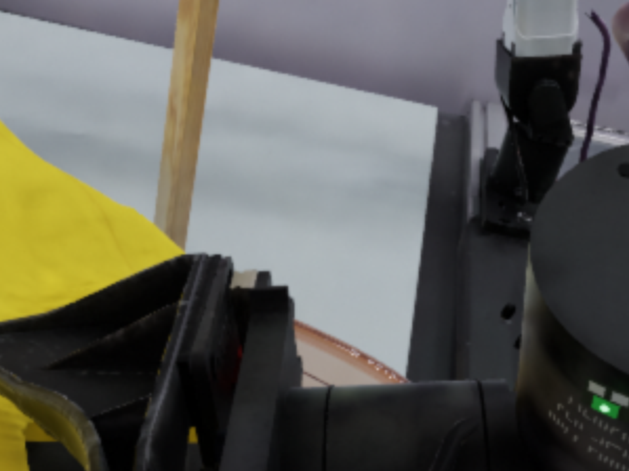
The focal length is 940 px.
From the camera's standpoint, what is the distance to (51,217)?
1.418 feet

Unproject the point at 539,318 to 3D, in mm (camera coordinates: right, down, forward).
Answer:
(38, 14, 162)

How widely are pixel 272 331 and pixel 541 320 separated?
0.093m

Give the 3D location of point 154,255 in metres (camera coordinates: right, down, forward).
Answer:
(-0.080, 0.010, 0.462)

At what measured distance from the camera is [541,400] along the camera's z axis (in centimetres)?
17.6

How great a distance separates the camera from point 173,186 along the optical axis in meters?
0.556

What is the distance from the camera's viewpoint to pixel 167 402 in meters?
0.206

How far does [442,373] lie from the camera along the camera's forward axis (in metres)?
0.700

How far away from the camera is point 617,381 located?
150 millimetres

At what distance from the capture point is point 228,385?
0.831 feet

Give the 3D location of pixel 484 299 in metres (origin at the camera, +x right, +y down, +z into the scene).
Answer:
(0.137, 0.053, 0.772)

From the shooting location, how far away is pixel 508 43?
0.899m

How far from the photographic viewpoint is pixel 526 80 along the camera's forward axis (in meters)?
0.884
